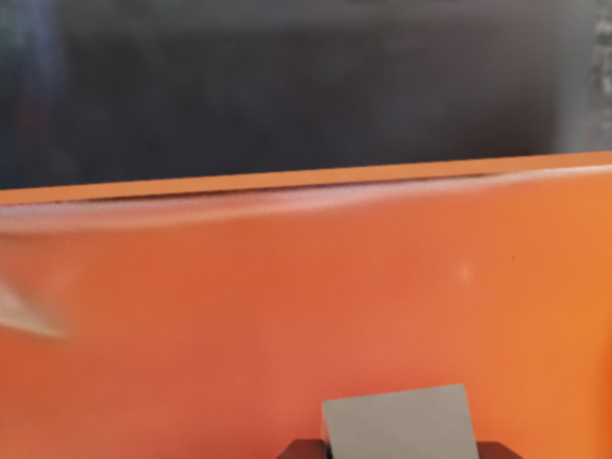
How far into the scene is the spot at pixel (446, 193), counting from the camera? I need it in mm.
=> 126 millimeters
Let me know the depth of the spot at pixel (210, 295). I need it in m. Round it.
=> 0.13 meters
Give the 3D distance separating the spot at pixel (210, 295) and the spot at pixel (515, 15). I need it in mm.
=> 136 millimeters
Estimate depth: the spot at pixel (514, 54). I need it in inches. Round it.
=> 9 inches
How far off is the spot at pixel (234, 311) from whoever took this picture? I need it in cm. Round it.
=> 14 centimeters
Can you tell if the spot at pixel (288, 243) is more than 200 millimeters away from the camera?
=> no
